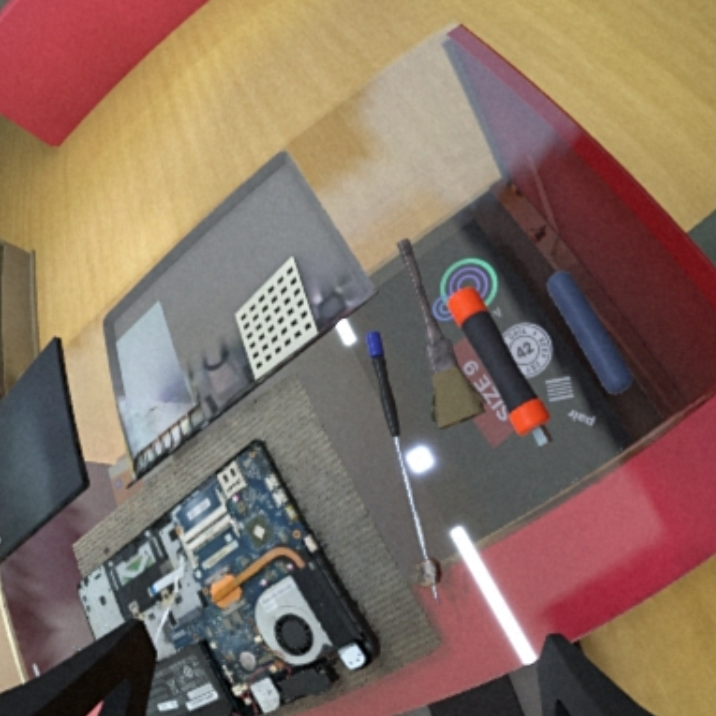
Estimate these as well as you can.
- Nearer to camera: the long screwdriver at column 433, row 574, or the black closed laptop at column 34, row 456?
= long screwdriver
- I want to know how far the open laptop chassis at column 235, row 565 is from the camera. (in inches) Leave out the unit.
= 19
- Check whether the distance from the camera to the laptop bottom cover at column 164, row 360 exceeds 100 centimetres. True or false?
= false
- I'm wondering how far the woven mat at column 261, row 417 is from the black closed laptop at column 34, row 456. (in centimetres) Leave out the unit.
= 41
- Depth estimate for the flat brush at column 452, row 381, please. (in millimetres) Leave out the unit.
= 424
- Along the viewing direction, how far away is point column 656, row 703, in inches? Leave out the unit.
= 36
